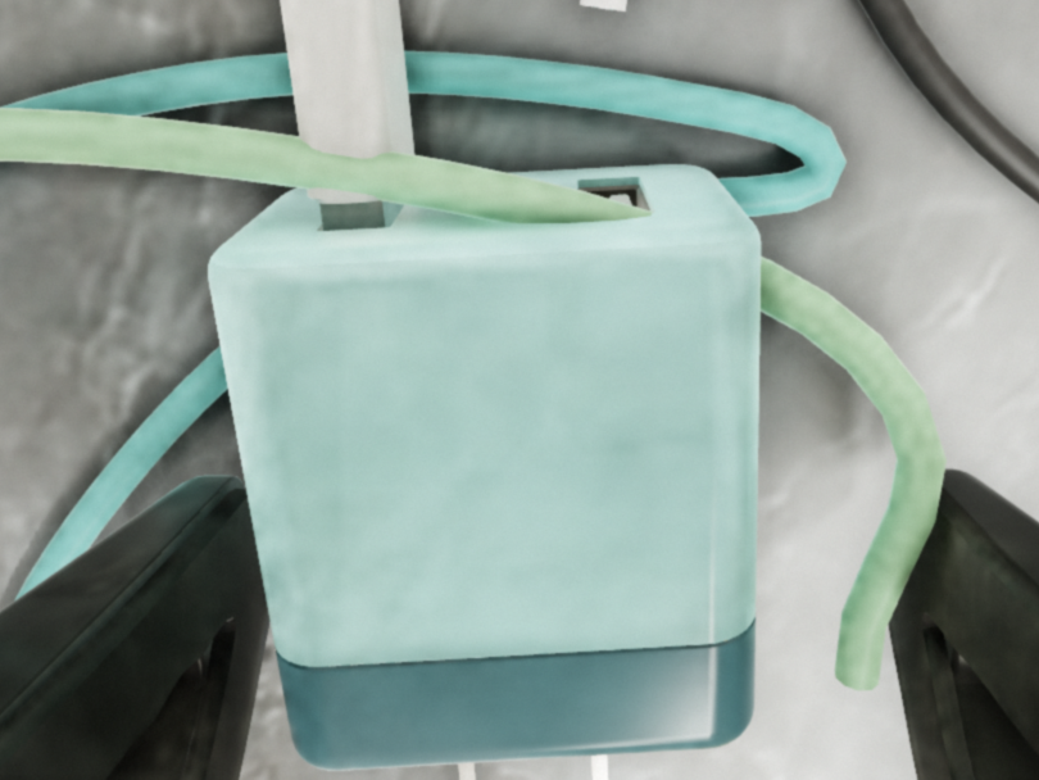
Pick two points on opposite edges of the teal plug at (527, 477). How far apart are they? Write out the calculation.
Physical size ≈ 3.8 cm
Endpoints: (246, 492), (758, 465)
Size in pixels = sqrt((758 - 246)^2 + (492 - 465)^2) = 513 px
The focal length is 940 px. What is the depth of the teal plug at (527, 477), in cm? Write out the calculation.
Depth = focal length * physical size / size in pixels = 940 * 3.8 / 513 = 7.0 cm
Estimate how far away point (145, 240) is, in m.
0.09
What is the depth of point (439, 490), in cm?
6.9
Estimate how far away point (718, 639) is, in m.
0.07
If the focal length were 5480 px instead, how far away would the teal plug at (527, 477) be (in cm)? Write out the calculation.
Depth = focal length * physical size / size in pixels = 5480 * 3.8 / 513 = 40.6 cm
